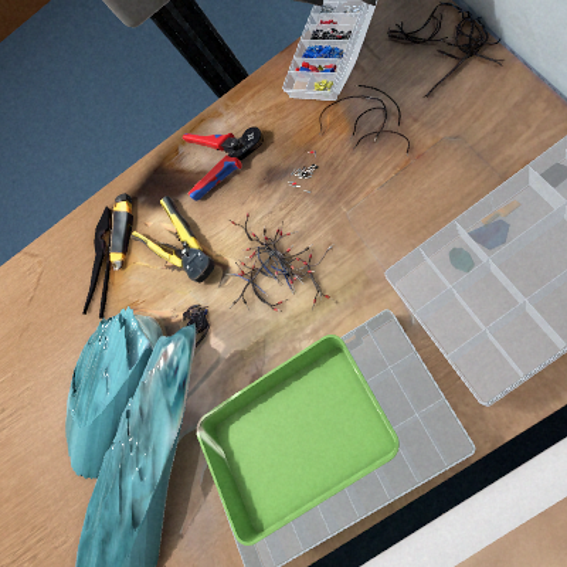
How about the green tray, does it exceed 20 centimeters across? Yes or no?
yes
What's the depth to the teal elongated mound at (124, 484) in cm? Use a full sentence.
The distance between the lens and the teal elongated mound at (124, 484) is 74.0 centimeters.
